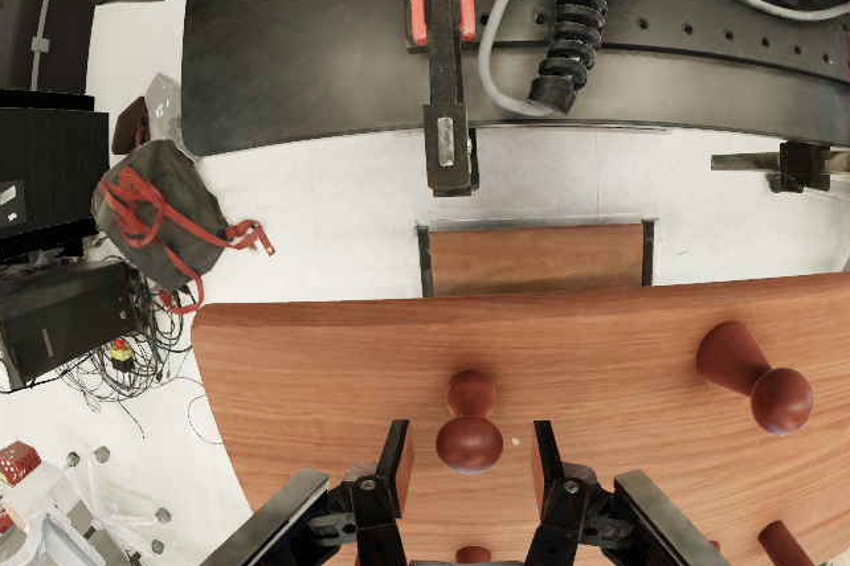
How much higher or lower than the tool line is the brown pawn at (743, 368), as seen by the wrist camera in centimeters? -> Just 1.8 centimetres up.
Compute the distance along the gripper's forward axis from the finger tips to the brown pawn at (743, 368). Answer in centimeters. -> It's 1.2 centimetres.
Please give the horizontal and the vertical move that line up the jaws with the surface at (411, 507). Answer in centimeters. -> Move the gripper 3.9 centimetres to the left and 9.2 centimetres down.
Could you work out how far sideways the hand has to go to line up with the brown pawn at (743, 368) in centimeters? -> Maybe 13.2 centimetres to the right.
Suppose you drive the end effector forward by 2 centimetres. Would you still come up short of the surface at (411, 507)? -> yes
